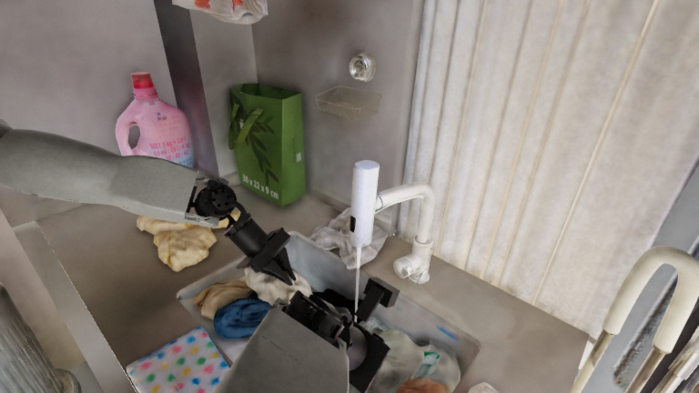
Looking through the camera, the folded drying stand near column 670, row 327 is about 53 centimetres away.
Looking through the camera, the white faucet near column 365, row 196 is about 53 centimetres away.
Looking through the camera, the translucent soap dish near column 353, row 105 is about 74 centimetres away.
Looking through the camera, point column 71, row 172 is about 54 centimetres away.
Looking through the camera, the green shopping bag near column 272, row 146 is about 92 centimetres away.
